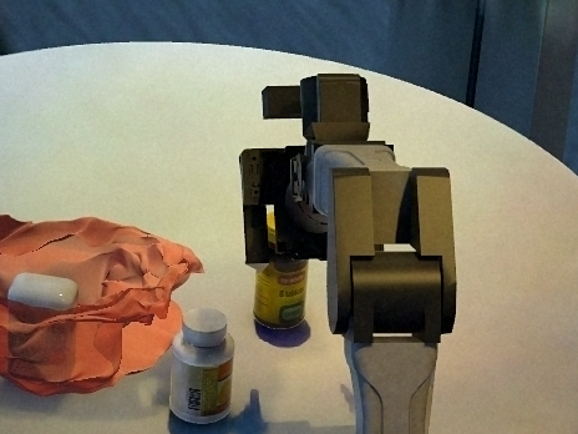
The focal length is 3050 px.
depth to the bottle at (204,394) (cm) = 272
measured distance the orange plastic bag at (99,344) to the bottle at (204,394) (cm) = 11
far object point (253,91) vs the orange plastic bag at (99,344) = point (253,91)
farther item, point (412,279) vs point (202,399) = point (202,399)
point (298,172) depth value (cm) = 253
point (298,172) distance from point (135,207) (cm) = 54
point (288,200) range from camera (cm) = 266
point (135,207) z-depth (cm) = 305
